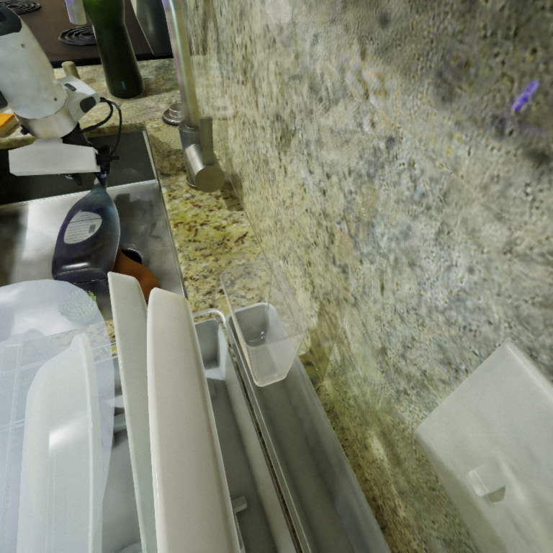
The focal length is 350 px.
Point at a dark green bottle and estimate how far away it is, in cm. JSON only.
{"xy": [105, 27], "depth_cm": 74.7}
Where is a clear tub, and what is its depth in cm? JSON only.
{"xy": [280, 315], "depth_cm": 32.3}
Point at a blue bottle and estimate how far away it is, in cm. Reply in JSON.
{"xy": [98, 217], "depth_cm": 70.6}
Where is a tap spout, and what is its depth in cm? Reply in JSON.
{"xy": [179, 24], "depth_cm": 45.6}
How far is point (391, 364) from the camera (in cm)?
24.0
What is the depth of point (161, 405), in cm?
8.4
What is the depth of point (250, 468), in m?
0.32
